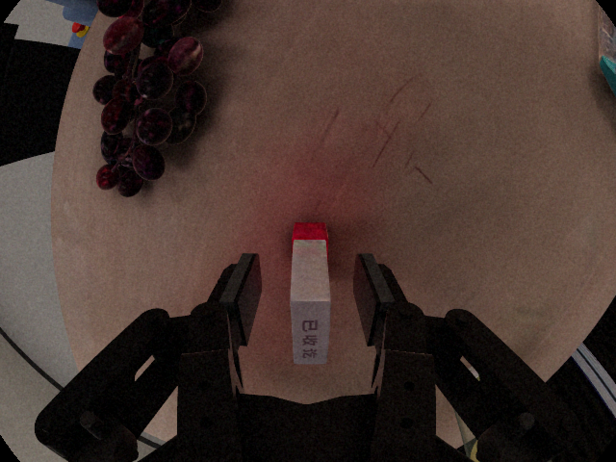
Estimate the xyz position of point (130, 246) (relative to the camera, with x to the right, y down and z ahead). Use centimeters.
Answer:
(-12.3, 1.1, 14.6)

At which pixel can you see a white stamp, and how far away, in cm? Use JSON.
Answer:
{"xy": [310, 235], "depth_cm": 12.2}

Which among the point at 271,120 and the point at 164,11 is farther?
the point at 271,120

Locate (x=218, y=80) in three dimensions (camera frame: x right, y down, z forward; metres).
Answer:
(-0.046, -0.077, 0.109)

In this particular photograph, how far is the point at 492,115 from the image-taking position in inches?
4.39

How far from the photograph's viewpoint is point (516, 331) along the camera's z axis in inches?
7.10

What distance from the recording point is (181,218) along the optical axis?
13.8 centimetres

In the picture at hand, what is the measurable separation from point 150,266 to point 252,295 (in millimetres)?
100

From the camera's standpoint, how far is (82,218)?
13.8 cm

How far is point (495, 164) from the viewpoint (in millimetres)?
123

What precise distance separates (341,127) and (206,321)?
0.344 feet

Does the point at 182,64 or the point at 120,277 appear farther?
the point at 120,277

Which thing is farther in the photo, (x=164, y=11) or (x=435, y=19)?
(x=435, y=19)

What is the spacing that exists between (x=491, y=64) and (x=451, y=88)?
0.121 ft

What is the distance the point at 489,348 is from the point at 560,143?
17.7cm

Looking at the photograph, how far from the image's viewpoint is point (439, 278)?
0.153m

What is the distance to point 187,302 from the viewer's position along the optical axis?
0.532 feet

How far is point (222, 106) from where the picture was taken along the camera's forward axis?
115 mm
